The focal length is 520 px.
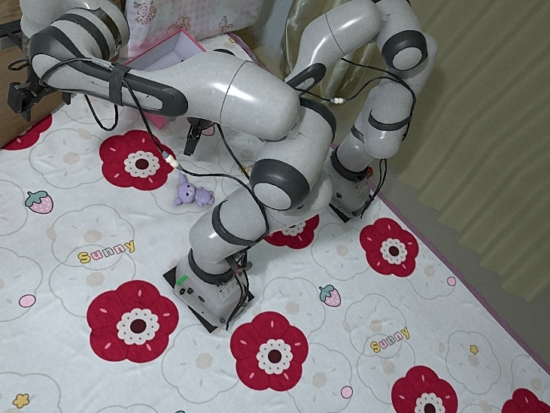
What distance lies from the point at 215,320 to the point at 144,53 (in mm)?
862

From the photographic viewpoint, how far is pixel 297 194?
2.763ft

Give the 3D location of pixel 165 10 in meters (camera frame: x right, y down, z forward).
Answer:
(-0.346, -0.615, 1.637)

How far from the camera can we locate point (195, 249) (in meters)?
1.114

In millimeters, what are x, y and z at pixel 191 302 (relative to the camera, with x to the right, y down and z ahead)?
(-225, 259, 1397)

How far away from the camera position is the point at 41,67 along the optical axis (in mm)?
786

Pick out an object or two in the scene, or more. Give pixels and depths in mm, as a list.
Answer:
- purple plush toy [201, 198]: 1562 mm

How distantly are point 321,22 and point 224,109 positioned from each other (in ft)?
1.725

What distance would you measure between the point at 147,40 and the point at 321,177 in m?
0.998

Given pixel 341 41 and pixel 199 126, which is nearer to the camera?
pixel 341 41

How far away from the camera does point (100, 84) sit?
792mm

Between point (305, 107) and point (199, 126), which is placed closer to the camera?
point (305, 107)

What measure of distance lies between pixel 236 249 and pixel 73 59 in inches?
20.35

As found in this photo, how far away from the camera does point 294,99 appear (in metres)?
0.818

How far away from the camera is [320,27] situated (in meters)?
1.216

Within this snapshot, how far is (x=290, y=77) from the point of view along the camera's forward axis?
124.4cm

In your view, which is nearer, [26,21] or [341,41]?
[26,21]

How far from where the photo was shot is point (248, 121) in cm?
81.4
